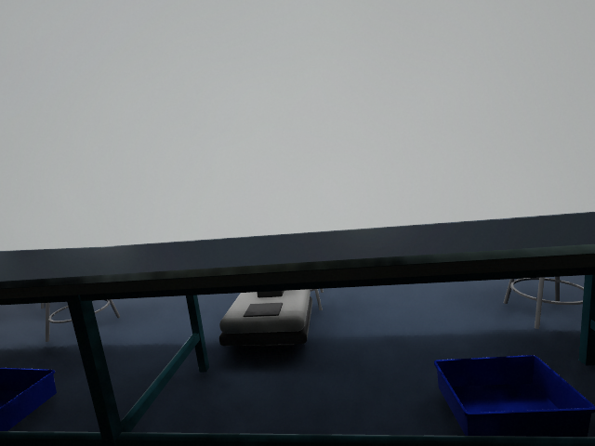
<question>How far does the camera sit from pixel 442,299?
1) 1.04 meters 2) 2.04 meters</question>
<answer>2</answer>
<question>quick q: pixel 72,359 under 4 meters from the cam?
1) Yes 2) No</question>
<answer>1</answer>
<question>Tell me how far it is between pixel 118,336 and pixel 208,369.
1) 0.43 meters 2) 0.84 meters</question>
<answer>2</answer>
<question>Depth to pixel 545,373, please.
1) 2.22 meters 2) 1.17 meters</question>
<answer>2</answer>
